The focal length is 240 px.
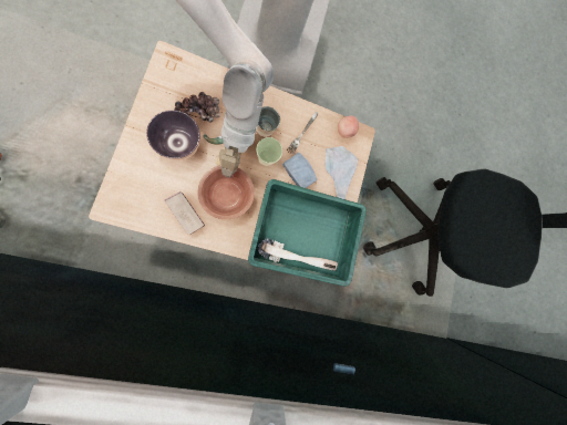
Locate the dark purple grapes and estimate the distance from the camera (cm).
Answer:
[204,103], 76.0 cm

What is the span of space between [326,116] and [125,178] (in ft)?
2.259

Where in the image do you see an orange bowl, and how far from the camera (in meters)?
(223, 193), 0.776 meters

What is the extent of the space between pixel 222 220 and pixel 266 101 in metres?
0.436

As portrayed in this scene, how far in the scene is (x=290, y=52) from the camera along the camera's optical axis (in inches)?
39.19

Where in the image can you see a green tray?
[298,227]

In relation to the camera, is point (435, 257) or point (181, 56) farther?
point (435, 257)

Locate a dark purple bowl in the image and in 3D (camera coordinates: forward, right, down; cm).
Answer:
[181,135], at (76.0, -32.1, -24.1)

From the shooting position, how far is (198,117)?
78.2 centimetres

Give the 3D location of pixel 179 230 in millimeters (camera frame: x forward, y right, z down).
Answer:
(744, -318, 56)

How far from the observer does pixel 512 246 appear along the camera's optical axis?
96.6 cm

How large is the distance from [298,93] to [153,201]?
839 mm

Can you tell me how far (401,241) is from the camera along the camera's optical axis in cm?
125.8

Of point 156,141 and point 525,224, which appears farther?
point 525,224

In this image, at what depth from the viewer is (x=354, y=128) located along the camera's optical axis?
2.685 ft

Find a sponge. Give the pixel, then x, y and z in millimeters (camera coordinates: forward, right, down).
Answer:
[299,165], at (812, 54, -158)

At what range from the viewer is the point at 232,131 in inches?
22.93

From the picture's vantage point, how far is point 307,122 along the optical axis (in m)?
0.859

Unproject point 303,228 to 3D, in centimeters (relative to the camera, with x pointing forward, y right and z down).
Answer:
(82.3, 7.0, 5.4)

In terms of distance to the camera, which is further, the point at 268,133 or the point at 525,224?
the point at 525,224

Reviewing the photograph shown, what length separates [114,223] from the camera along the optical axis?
2.324 ft

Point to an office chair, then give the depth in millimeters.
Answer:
(503, 220), 967 millimeters

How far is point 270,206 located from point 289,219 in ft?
0.254
